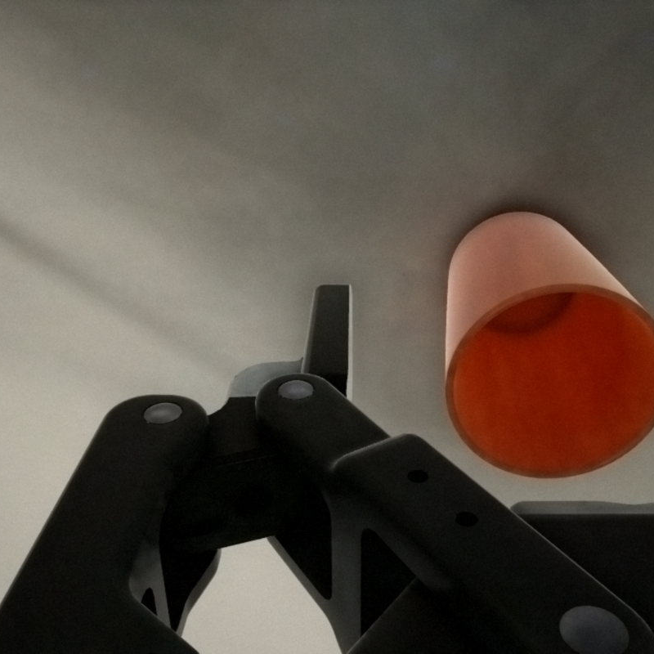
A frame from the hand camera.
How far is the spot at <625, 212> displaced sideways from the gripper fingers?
Best guess: 27 millimetres to the right.
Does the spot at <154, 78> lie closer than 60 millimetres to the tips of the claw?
no
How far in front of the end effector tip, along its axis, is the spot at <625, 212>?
26 millimetres or so.
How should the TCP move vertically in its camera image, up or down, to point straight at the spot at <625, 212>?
Looks like up.
